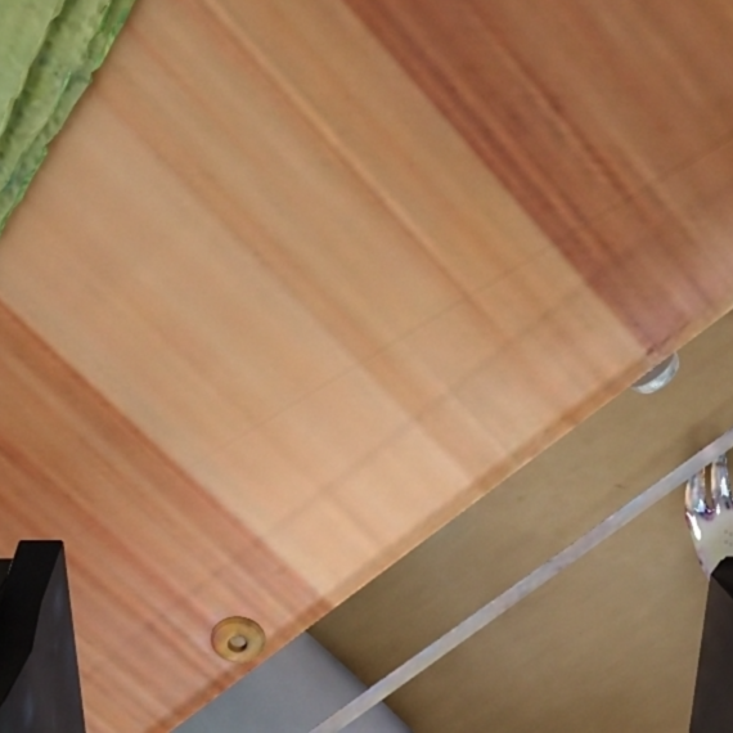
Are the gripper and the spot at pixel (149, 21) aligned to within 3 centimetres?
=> No.
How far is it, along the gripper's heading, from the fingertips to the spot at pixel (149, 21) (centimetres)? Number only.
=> 6.6
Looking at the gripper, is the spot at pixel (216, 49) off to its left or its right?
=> left
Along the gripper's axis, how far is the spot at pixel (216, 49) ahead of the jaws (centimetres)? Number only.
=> 6.7
